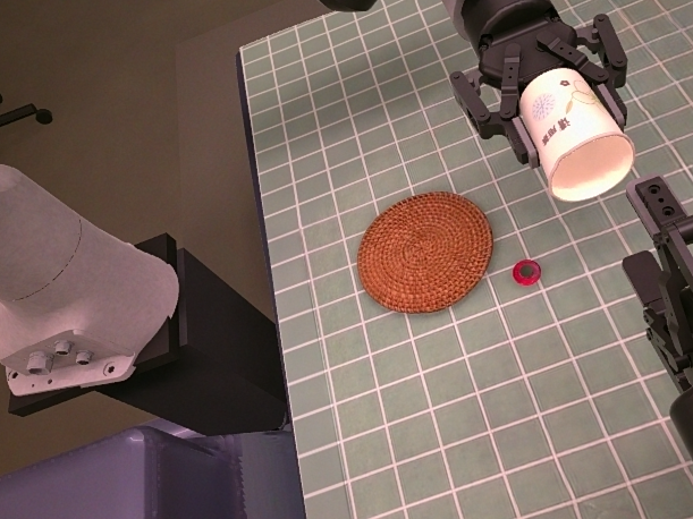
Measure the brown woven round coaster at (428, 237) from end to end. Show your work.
True size ≈ 15.3 cm
Endpoints: (358, 252), (491, 252)
Size in pixels = 491 - 358 = 133 px
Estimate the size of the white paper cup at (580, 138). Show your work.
True size ≈ 9.9 cm
Endpoints: (556, 69), (600, 194)
Size in pixels = √((600 - 556)² + (194 - 69)²) = 133 px
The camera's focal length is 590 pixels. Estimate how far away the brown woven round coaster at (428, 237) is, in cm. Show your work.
Distance from the camera = focal length · true size / size in pixels = 590 · 15.3 / 133 = 67.9 cm
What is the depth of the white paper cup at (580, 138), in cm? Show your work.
Distance from the camera = focal length · true size / size in pixels = 590 · 9.9 / 133 = 43.9 cm
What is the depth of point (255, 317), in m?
0.904
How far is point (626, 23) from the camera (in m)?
0.758
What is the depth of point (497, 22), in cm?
47.9
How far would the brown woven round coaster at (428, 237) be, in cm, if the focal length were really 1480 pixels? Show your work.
Distance from the camera = focal length · true size / size in pixels = 1480 · 15.3 / 133 = 170.3 cm
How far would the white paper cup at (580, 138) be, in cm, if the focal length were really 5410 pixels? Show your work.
Distance from the camera = focal length · true size / size in pixels = 5410 · 9.9 / 133 = 402.7 cm
